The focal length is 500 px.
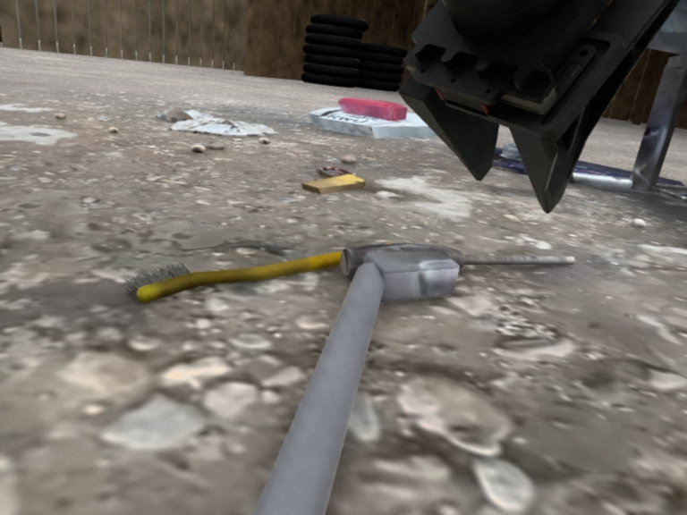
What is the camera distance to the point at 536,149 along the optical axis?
0.218 metres

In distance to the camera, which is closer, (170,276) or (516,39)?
(516,39)

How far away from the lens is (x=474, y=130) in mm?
286

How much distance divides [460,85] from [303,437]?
16.2 cm

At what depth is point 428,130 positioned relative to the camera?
1526 millimetres

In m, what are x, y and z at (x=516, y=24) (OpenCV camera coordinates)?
(0.070, -0.094, 0.204)

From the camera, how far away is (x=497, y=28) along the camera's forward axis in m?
0.207

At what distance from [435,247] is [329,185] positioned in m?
0.288

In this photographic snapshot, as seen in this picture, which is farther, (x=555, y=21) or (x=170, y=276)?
(x=170, y=276)

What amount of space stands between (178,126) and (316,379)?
3.131 feet

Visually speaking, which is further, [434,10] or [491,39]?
[434,10]

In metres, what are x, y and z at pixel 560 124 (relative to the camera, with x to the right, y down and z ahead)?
(0.087, -0.053, 0.202)

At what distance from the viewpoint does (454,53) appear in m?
0.223

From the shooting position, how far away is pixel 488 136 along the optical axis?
11.61 inches

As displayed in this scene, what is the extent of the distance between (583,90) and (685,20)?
74.3cm

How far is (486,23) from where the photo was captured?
0.207 m

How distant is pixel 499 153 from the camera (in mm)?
1269
